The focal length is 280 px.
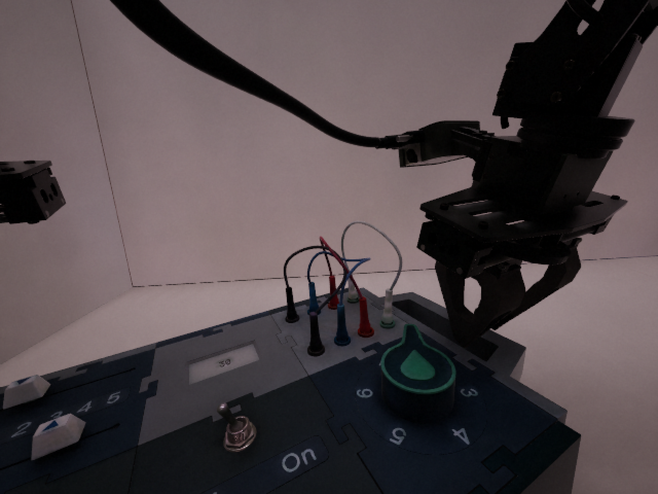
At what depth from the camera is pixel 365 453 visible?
5.35 inches

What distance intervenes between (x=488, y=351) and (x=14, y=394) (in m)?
0.33

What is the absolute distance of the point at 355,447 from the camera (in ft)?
0.46

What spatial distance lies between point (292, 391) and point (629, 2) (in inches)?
9.60

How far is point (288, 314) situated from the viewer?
0.855 ft

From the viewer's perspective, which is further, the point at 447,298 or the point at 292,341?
the point at 292,341

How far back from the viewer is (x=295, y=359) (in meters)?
0.21

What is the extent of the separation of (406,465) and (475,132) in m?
0.20

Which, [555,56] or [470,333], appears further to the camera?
[470,333]

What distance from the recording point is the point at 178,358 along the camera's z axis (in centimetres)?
22.0

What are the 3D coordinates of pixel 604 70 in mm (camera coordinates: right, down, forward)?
(124, -80, 125)

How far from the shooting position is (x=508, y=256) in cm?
15.1

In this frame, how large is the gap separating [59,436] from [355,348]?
17.8cm

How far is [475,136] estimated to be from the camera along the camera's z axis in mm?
190

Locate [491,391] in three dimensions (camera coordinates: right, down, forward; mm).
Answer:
(98, 87, 166)

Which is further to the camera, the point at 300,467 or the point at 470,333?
the point at 470,333

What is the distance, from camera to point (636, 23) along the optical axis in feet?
0.45
